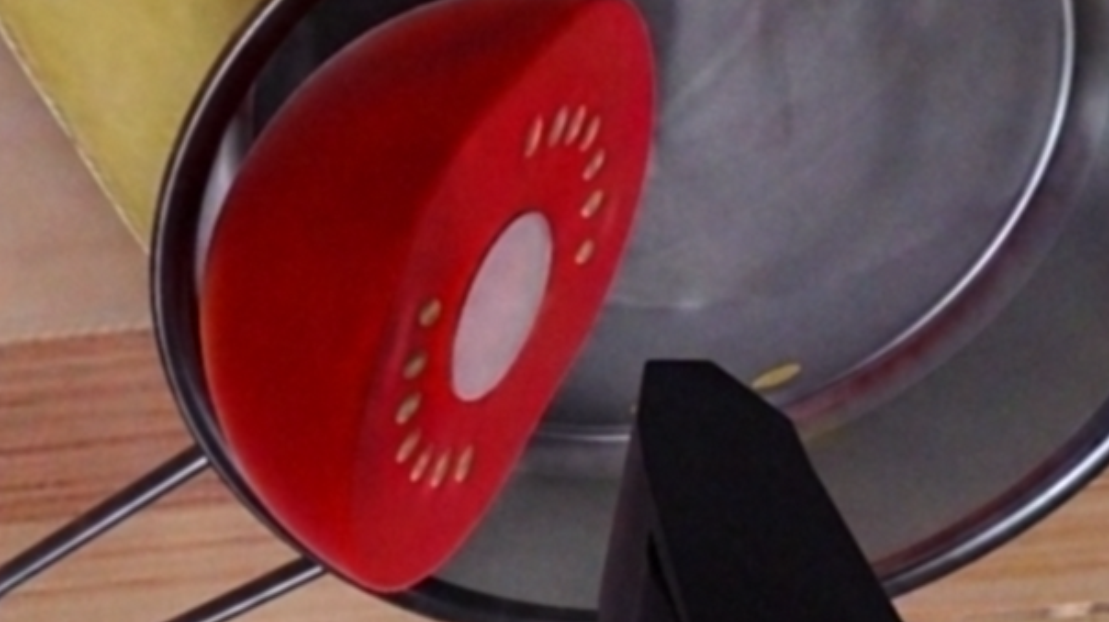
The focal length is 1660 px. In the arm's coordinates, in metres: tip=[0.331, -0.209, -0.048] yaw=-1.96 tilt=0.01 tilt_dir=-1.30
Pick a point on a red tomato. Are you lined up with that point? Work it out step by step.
Red tomato: at (447, 314)
Where the gripper would land: (292, 429)
Error right in the image ~ 0.013 m
Error up in the image ~ 0.005 m
Image right, in the arm's axes = (cos(yaw), sin(yaw)) = (cos(-1.96), sin(-1.96)) = (-0.379, -0.925)
Image up, in the arm's axes = (-sin(yaw), cos(yaw)) = (0.925, -0.379)
Move = error right * image right + error up * image up = 0.013 * (-0.379, -0.925) + 0.005 * (0.925, -0.379) = (0.000, -0.014) m
Target = tip + move = (0.331, -0.209) + (0.000, -0.014) = (0.331, -0.223) m
Distance to move = sqrt(0.000**2 + (-0.014)**2) = 0.014 m
Lined up (within 0.02 m)? 0.014 < 0.02, so yes
